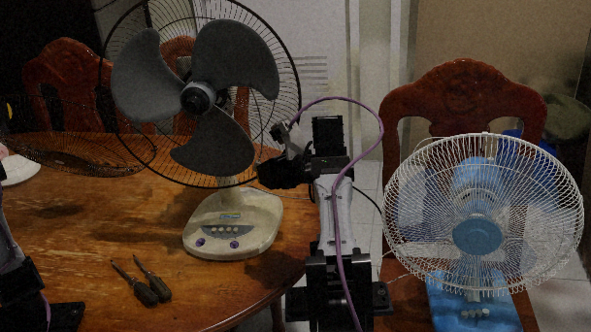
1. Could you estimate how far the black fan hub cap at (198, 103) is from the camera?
110.4 cm
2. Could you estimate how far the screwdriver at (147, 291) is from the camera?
115.0 cm
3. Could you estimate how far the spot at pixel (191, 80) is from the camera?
118.2 cm
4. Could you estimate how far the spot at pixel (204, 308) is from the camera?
112.7 cm
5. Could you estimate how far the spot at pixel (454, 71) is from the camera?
144.3 cm
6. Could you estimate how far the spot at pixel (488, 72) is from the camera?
143.0 cm
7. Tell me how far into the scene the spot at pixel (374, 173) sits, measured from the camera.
297.7 cm
